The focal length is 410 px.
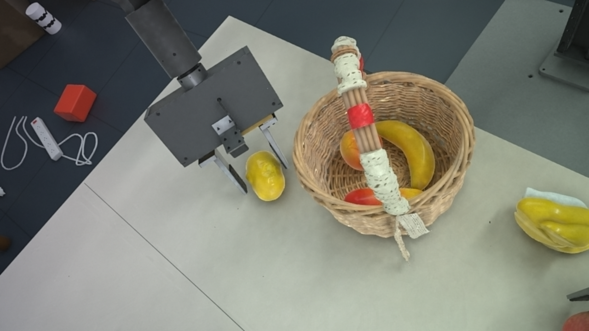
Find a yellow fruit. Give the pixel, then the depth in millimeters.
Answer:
(258, 167), 585 millimeters

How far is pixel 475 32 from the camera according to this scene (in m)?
1.532

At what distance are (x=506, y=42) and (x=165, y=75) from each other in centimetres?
147.4

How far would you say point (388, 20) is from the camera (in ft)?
5.526

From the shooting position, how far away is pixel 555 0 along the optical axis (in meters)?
1.483

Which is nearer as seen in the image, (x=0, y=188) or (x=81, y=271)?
(x=81, y=271)

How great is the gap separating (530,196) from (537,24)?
884 millimetres

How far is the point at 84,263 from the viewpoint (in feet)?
2.202

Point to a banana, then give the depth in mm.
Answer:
(404, 139), 539 mm

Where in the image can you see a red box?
(81, 99)

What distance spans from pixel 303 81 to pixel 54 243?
1.680 ft

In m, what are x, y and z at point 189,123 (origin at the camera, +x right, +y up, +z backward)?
(-0.133, 0.053, -0.519)

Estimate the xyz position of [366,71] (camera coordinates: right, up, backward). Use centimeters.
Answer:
(19.9, 25.9, -112.6)

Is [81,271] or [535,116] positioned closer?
[81,271]

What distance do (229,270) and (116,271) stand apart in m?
0.198

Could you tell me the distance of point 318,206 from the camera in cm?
58.4

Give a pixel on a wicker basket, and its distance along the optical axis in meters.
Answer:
[416, 219], 0.446 meters

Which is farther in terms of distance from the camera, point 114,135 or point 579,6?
point 114,135

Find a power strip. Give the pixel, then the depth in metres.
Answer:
(48, 138), 2.001 metres

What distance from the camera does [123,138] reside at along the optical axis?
2.501 feet

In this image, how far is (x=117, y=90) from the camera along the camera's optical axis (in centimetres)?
203.3

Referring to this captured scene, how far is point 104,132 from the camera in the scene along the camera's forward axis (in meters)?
1.939
